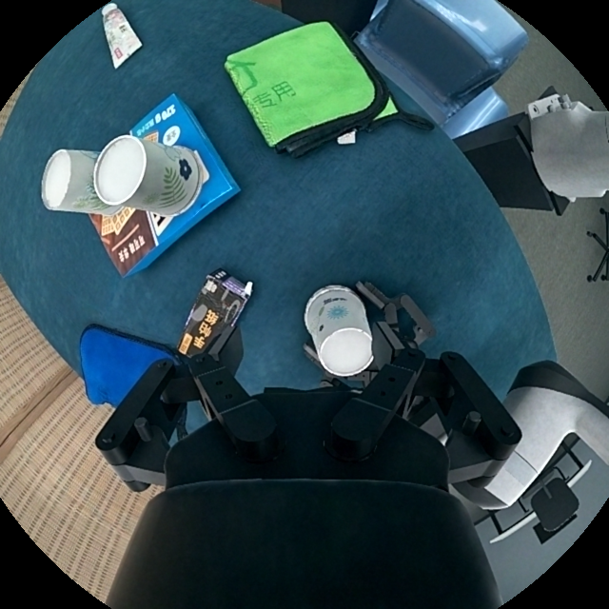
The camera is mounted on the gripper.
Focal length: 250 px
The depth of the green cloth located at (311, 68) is 17.5 cm.
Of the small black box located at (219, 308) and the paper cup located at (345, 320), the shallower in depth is the paper cup.
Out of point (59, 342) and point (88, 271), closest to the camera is point (88, 271).
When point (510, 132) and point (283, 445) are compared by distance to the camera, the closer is point (283, 445).
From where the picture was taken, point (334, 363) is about 21.7 cm away.
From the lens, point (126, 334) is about 30.1 cm away.
